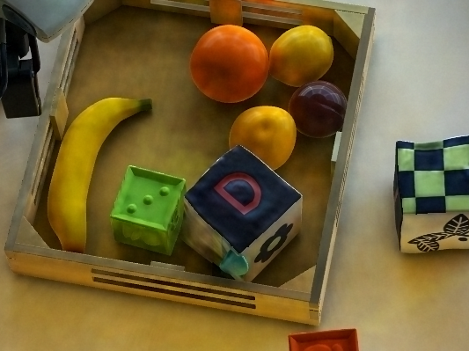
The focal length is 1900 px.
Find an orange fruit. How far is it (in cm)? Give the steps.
Location: (240, 62)
Edge pixels: (212, 99), (247, 29)
Apparent size = √((247 − 212)² + (99 − 29)²) = 78 px
Actual size ≈ 7.2 cm
Depth = focal length × actual size ÷ apparent size = 1900 × 7.2 ÷ 78 = 175.4 cm
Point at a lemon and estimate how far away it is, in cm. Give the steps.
Location: (312, 49)
Edge pixels: (269, 56), (333, 56)
Apparent size = 333 − 269 = 64 px
Actual size ≈ 5.9 cm
Depth = focal length × actual size ÷ apparent size = 1900 × 5.9 ÷ 64 = 175.2 cm
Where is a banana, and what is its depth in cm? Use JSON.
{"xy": [77, 157], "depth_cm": 172.3}
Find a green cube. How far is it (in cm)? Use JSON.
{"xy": [135, 208], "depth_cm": 167.8}
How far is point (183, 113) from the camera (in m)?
1.77
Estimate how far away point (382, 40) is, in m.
1.80
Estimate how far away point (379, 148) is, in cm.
175.3
